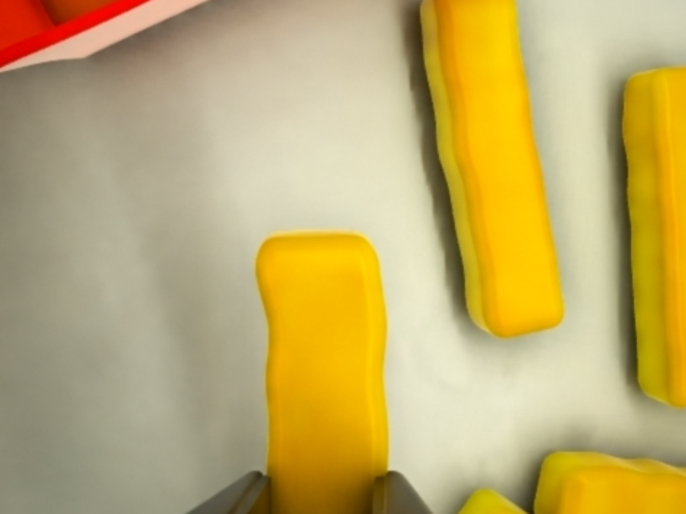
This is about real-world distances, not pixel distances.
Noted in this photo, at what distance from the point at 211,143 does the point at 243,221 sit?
0.040 feet

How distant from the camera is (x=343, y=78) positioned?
145 millimetres

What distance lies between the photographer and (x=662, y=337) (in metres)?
0.15

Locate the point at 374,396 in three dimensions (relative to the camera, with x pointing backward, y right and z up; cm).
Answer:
(-9.8, 0.3, -1.4)

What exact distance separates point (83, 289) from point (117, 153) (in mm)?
20

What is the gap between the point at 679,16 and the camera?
15.3cm

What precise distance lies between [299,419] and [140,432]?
2.09 inches

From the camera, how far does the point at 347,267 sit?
0.10m

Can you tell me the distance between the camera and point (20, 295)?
13.9cm

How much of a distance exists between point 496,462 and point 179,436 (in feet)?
0.16

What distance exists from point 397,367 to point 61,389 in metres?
0.05

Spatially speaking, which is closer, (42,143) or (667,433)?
(42,143)

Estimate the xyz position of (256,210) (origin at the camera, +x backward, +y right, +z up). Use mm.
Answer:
(-144, -13, 7)

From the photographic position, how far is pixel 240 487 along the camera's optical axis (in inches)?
3.59

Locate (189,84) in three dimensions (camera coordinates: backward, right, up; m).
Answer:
(-0.141, -0.022, 0.025)

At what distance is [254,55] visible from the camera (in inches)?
5.59

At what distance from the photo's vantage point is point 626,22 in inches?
5.96

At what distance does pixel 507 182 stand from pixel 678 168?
0.03 meters

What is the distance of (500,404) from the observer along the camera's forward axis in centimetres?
15.3
